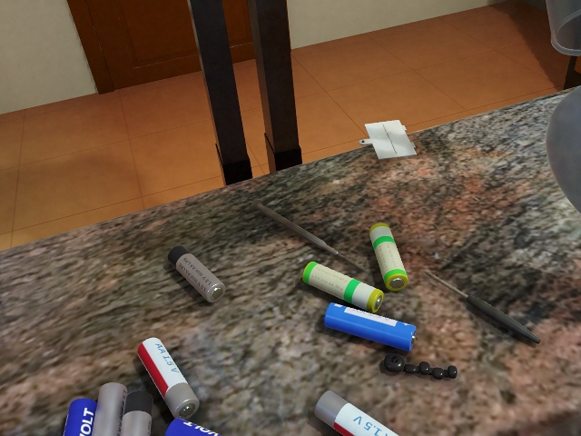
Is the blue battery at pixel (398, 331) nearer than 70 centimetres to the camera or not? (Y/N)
Y
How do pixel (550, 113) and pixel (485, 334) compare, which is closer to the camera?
pixel (485, 334)
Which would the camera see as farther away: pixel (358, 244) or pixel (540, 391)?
pixel (358, 244)
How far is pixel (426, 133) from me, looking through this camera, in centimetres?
46.5
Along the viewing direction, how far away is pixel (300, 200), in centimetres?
40.9
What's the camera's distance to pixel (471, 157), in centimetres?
43.2
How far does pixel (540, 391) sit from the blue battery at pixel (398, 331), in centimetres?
7.5
